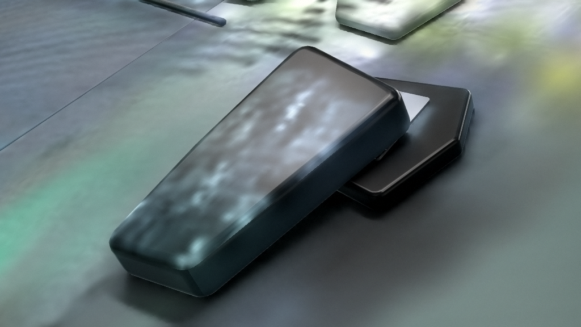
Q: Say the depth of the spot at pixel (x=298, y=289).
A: 55.6 cm
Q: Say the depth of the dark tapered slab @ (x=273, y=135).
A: 61.0 cm
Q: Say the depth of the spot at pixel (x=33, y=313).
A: 60.6 cm
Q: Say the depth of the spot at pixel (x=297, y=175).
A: 57.3 cm
